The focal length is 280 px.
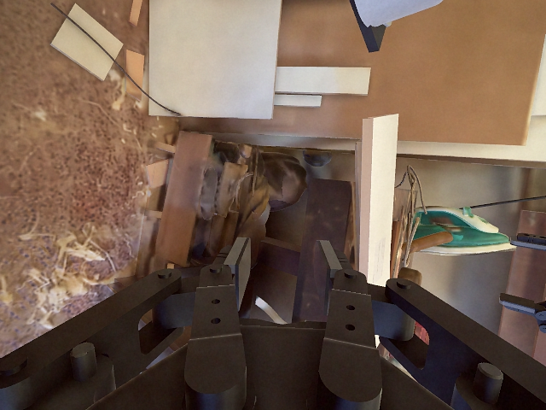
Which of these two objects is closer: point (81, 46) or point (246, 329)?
point (246, 329)

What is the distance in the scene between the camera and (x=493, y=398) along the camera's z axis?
0.066 m

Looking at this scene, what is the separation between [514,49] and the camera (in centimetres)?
69.5

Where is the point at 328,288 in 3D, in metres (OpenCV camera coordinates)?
(0.023, 0.035, 0.120)

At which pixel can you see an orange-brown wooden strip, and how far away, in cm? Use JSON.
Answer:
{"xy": [134, 12], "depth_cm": 90.4}

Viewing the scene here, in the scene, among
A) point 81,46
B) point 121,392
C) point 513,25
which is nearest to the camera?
point 121,392

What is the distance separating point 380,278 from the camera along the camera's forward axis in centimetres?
51.3

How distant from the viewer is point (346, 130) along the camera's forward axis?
0.855m

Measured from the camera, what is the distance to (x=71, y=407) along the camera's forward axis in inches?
2.49

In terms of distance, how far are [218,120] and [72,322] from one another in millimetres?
1013

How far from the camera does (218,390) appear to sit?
5.1 cm

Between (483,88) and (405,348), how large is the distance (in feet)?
2.835

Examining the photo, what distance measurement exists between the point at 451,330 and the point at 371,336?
1.12 inches

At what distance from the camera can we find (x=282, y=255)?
42.23 inches

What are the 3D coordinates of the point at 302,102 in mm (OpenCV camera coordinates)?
(92, -319, 885)

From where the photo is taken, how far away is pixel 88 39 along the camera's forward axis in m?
0.816

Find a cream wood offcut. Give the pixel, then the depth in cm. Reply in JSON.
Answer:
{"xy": [85, 49], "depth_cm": 81.5}
